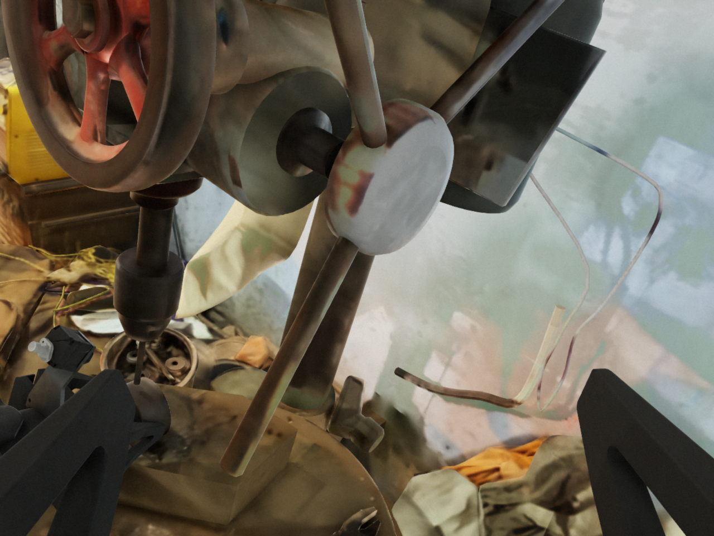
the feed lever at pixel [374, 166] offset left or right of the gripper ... 9 millimeters right
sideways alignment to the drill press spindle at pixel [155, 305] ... 162 millimeters left
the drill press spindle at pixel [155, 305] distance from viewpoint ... 427 millimeters
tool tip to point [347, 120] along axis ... 256 millimeters
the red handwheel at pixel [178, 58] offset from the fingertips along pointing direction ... 117 millimeters
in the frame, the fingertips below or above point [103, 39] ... below
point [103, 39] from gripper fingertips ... 187 millimeters
